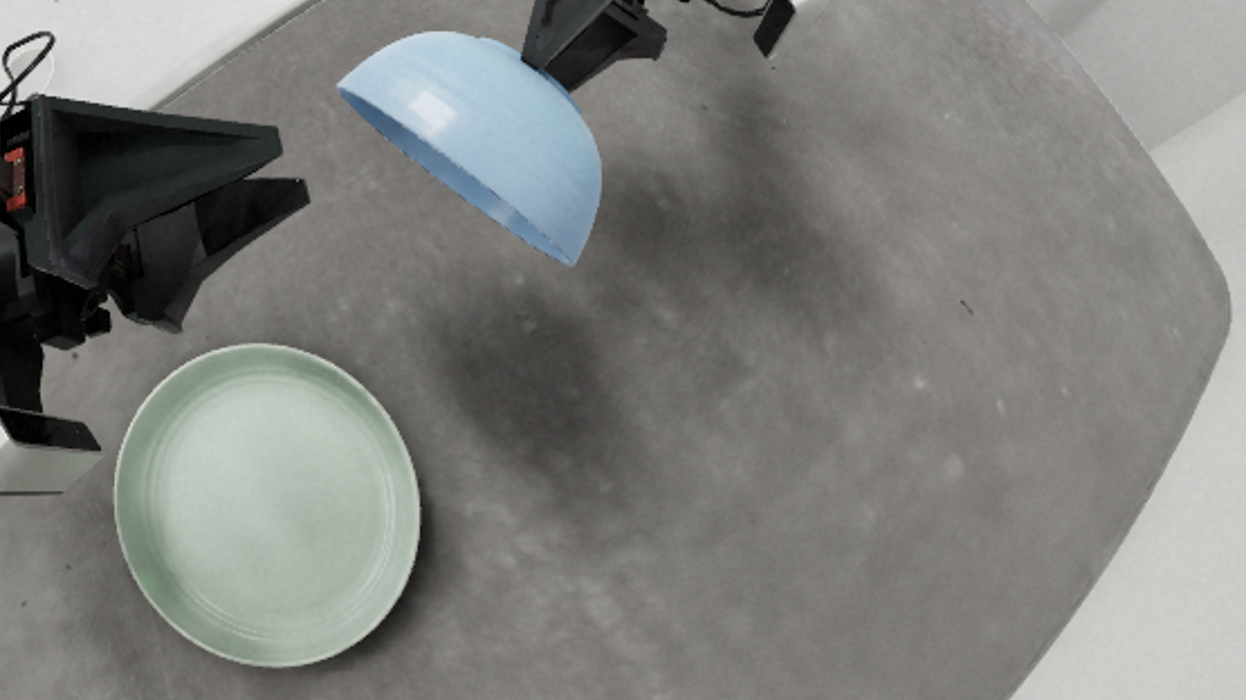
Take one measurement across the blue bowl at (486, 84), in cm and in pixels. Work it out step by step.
True size ~ 11.1 cm
Edges: (387, 47), (599, 206)
Size in the image = sqrt((599 - 387)**2 + (206 - 47)**2) = 265 px
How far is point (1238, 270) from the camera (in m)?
0.548
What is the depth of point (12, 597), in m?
0.372
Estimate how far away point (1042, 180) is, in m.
0.514
